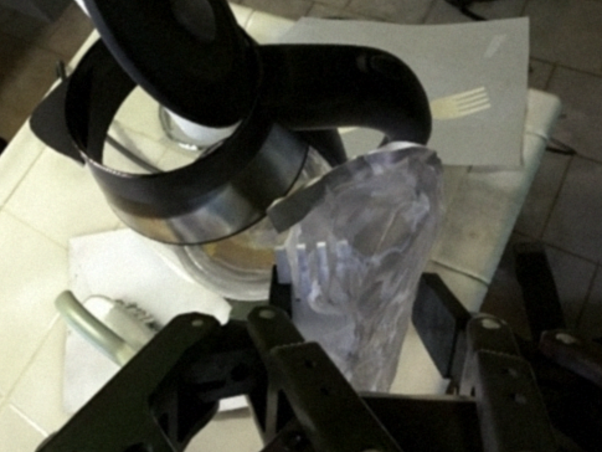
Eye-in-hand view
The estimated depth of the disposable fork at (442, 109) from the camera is 44 cm.
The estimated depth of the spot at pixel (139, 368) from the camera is 10 cm.
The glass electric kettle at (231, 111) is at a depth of 19 cm.
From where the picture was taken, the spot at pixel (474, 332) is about 12 cm away.
